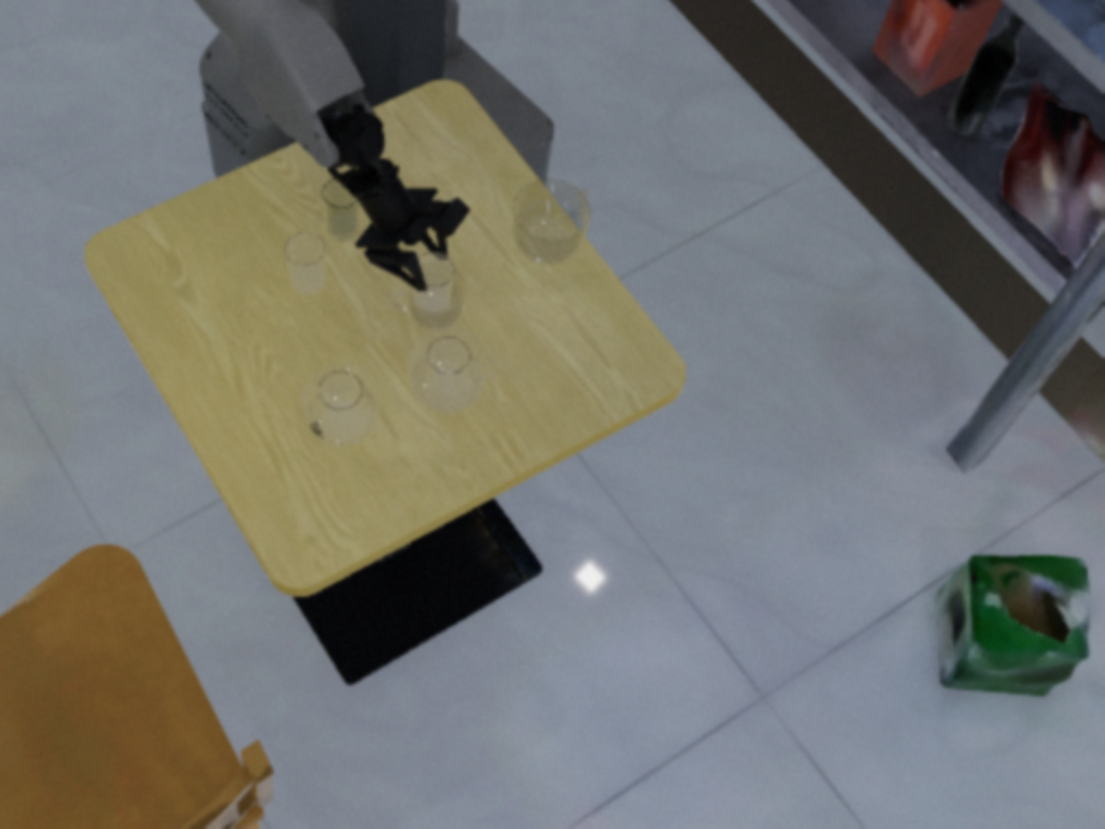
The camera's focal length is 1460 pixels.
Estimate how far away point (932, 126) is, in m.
2.369
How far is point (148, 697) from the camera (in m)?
2.019
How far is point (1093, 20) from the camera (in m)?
2.004
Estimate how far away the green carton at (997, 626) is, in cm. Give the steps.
Real span ≈ 24.3 cm
Endpoints: (935, 626), (1089, 626)
Span in the image = 1089 - 935 = 154 px
Depth = focal length × real span / span in the image = 1460 × 24.3 / 154 = 230.4 cm
